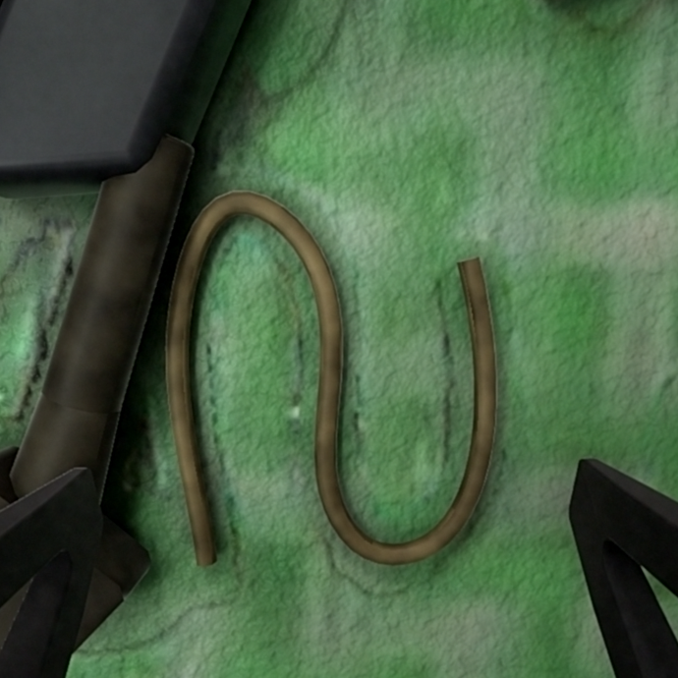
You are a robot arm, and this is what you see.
How far is the surface at <86, 485> from the surface at <118, 558>? Answer in millimetres.
approx. 36 millimeters
How far is the surface at <154, 243> from where the picture was taken? Answer in millimetres.
approx. 131 millimeters
Is the surface at <182, 116> at less than 55 millimeters from the camera? Write 1 for yes and 0 for no.
0
